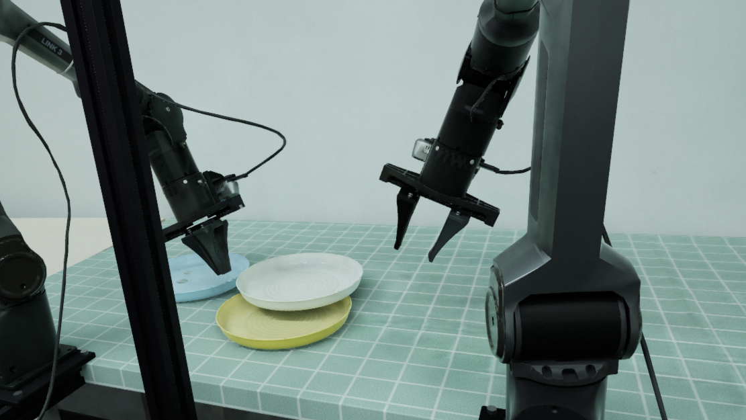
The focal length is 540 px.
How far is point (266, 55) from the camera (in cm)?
110.7
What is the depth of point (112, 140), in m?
0.420
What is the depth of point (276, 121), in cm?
114.7
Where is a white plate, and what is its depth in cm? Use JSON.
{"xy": [321, 289], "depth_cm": 76.7}
